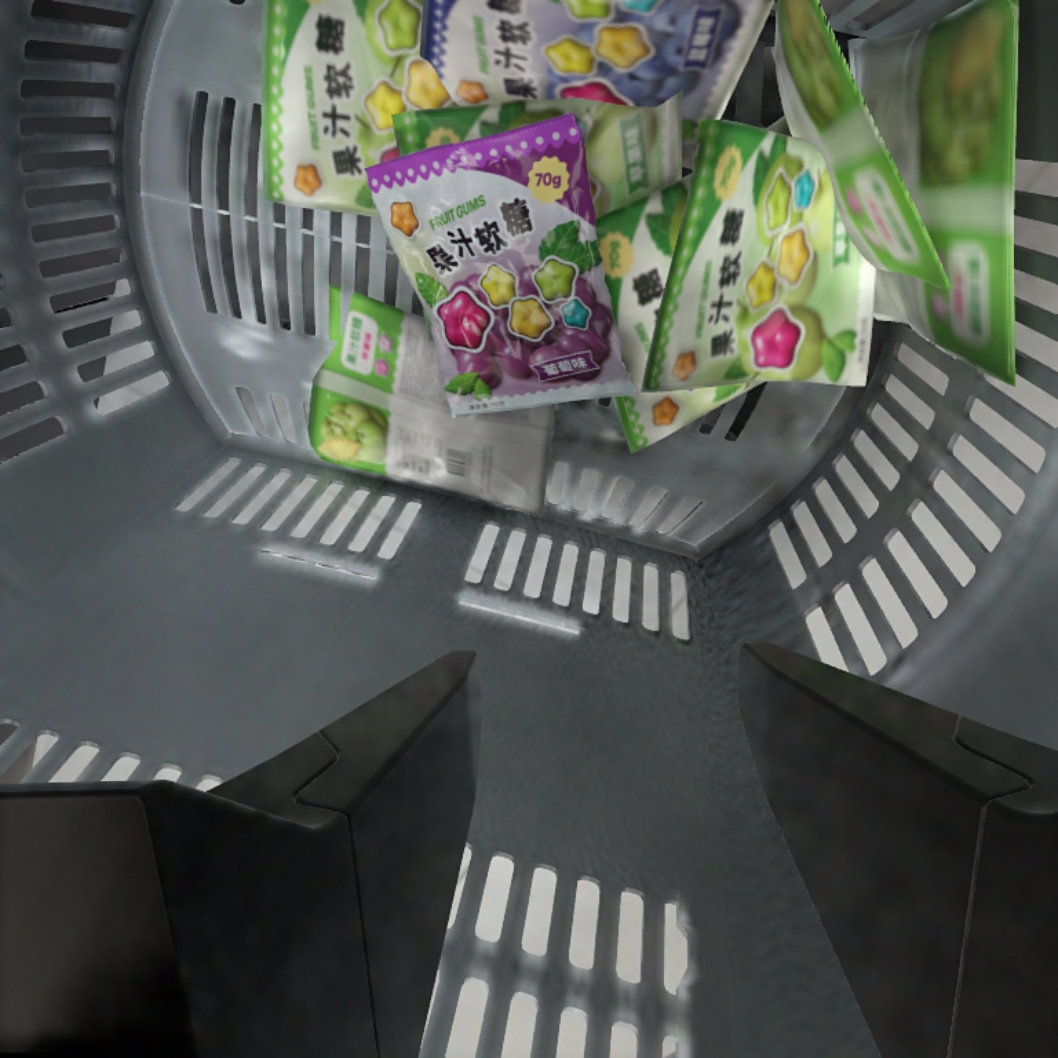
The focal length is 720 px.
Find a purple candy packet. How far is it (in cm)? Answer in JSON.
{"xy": [524, 236], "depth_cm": 31.8}
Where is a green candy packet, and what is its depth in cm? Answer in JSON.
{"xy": [744, 323], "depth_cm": 32.2}
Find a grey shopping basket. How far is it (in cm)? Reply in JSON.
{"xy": [88, 564], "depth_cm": 34.3}
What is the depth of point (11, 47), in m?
0.288
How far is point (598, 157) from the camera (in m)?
0.318
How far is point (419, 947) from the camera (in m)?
0.072
